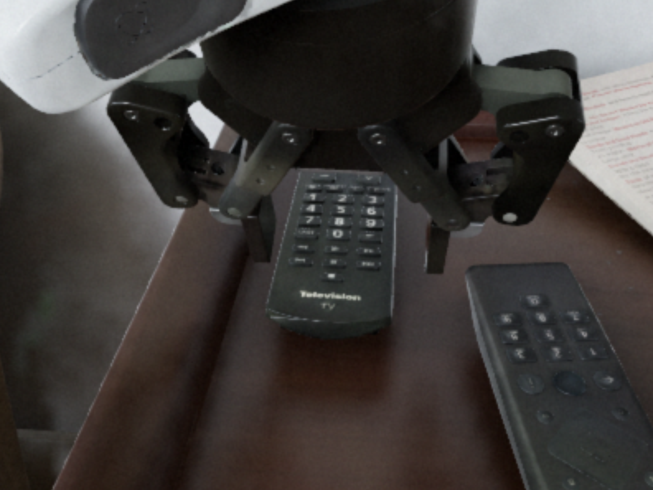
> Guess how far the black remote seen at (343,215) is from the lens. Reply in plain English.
It's 362 mm away.
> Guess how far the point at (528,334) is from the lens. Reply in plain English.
It's 294 mm away.
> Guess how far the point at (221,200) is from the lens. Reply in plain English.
It's 268 mm away.
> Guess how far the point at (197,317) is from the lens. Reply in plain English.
It's 310 mm away.
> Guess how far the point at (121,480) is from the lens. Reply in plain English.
It's 240 mm away.
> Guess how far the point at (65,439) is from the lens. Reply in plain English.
It's 875 mm away.
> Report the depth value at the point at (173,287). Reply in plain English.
The point at (173,287) sits about 316 mm away.
